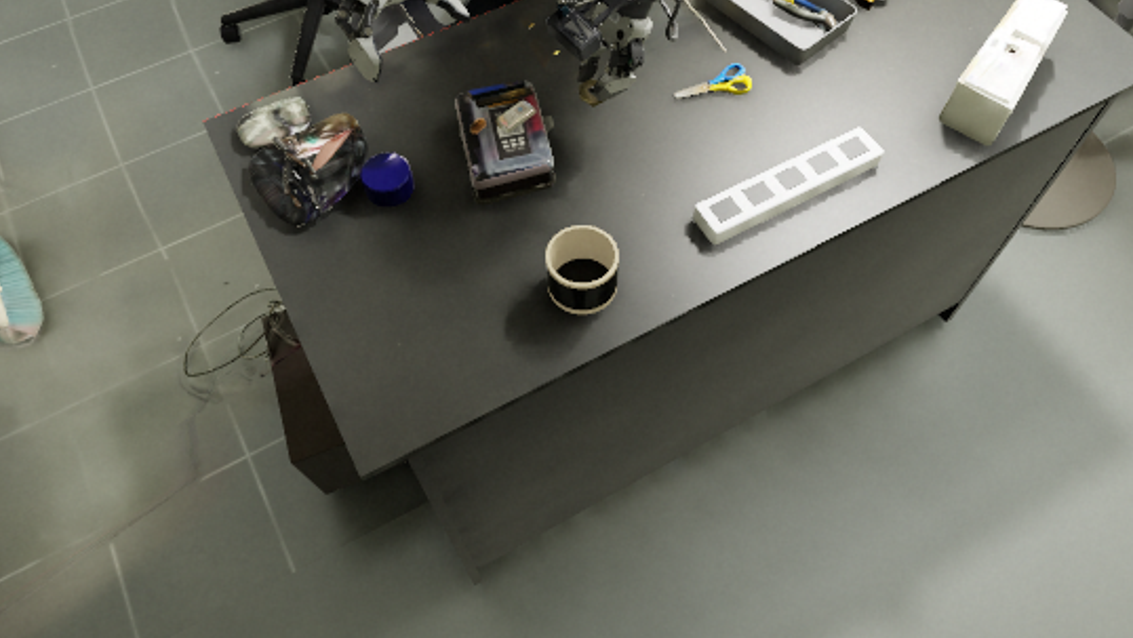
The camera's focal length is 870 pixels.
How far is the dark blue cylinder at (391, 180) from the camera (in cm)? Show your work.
True size ~ 7.2 cm
Edges: (360, 180), (414, 180)
Apparent size = 414 - 360 = 54 px
Depth = focal length * true size / apparent size = 870 * 7.2 / 54 = 116.0 cm
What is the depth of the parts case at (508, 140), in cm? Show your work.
True size ~ 13.5 cm
Edges: (501, 103), (520, 195)
Apparent size = sqrt((520 - 501)**2 + (195 - 103)**2) = 94 px
Depth = focal length * true size / apparent size = 870 * 13.5 / 94 = 124.9 cm
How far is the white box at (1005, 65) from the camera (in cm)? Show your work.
True size ~ 7.7 cm
Edges: (979, 50), (1029, 78)
Apparent size = sqrt((1029 - 979)**2 + (78 - 50)**2) = 57 px
Depth = focal length * true size / apparent size = 870 * 7.7 / 57 = 117.5 cm
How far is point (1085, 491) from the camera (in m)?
1.808
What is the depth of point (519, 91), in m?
1.232
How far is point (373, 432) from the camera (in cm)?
103.7
